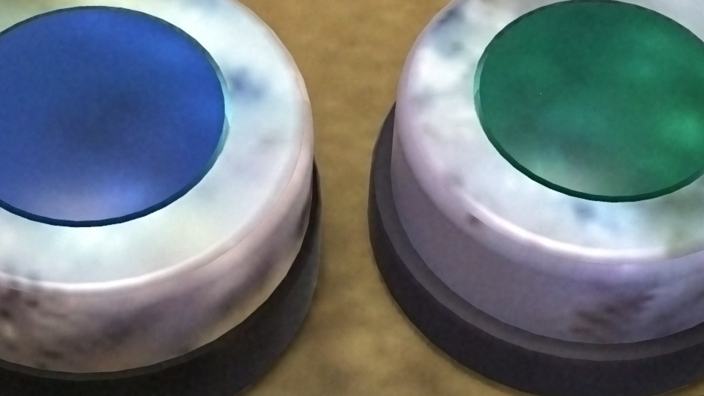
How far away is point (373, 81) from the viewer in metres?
0.377

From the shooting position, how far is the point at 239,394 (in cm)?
33.7

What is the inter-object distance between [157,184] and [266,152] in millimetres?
18

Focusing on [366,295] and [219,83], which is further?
[366,295]

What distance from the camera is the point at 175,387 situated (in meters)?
0.322

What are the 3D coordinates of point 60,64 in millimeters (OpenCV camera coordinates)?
(-45, -21, 323)

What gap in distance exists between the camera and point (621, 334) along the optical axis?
32.6cm

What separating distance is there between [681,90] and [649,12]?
0.76 inches

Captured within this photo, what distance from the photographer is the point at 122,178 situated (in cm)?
31.1

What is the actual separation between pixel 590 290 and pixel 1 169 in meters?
0.091

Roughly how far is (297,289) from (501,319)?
0.033m

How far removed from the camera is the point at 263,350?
33.1cm

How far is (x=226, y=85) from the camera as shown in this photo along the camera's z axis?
326 mm

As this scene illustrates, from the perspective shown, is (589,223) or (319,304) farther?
(319,304)

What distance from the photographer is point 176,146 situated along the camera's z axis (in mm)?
315

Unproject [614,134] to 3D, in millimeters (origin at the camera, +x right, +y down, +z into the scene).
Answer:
(41, -10, 323)

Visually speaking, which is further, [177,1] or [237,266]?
[177,1]

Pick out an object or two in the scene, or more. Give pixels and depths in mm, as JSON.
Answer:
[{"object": "green-topped light button", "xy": [695, 303], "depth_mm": 325}]
